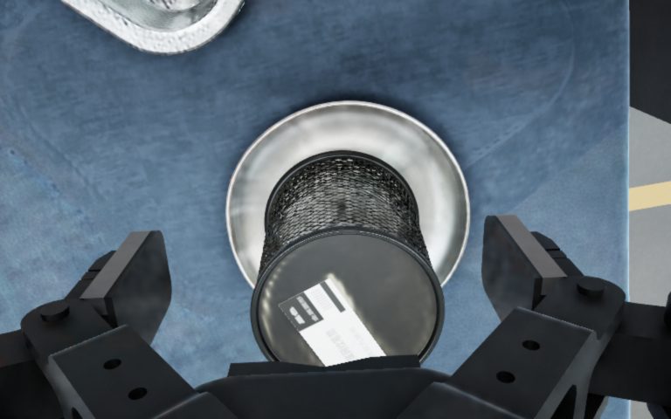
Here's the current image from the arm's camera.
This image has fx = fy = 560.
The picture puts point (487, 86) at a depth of 11.8 in.
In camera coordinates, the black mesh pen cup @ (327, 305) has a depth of 9.3 in.
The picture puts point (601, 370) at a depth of 4.1 in.
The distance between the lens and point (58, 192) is 12.6 in.
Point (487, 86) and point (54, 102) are 9.1 in apart.
